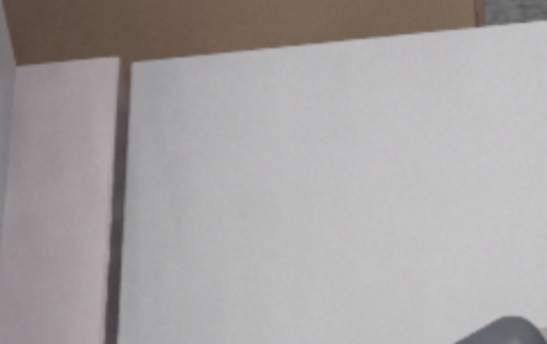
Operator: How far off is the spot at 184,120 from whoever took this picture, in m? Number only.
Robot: 0.402
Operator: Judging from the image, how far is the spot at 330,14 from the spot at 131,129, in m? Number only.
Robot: 0.043
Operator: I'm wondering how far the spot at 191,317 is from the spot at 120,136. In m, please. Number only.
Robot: 0.054
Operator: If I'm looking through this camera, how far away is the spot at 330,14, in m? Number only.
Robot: 0.411
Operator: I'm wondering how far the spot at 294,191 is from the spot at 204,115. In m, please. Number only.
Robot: 0.028
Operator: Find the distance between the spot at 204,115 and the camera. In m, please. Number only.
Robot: 0.402
